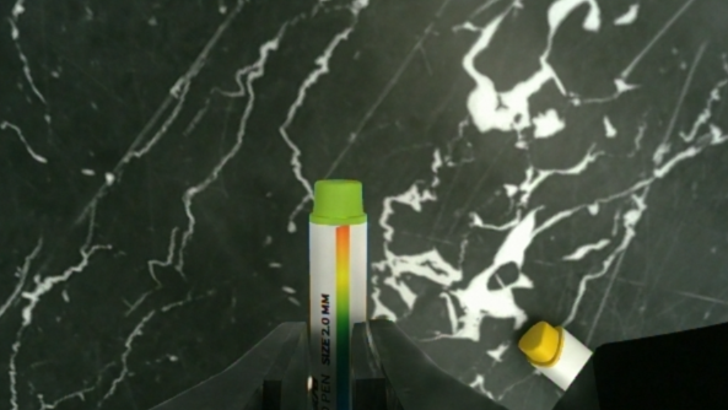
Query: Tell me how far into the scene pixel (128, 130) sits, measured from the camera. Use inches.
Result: 6.3
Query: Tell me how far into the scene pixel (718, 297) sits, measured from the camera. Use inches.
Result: 6.8
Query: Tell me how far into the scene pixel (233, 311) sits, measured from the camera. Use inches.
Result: 6.8
